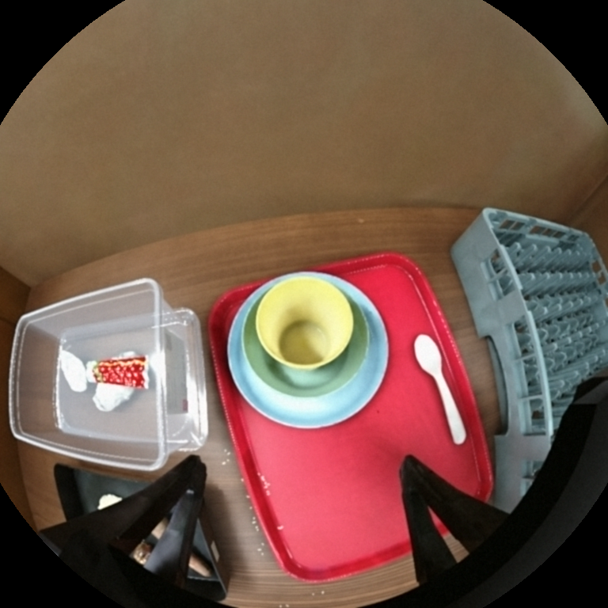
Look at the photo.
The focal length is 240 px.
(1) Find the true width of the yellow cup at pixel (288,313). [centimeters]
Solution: 7.5 cm
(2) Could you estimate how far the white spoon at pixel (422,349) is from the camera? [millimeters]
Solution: 286 mm
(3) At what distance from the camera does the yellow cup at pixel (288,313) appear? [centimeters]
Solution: 24.4 cm
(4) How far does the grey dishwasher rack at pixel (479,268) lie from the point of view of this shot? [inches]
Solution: 11.5 in
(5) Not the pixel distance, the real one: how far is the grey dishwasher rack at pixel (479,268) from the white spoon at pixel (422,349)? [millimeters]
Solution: 153 mm
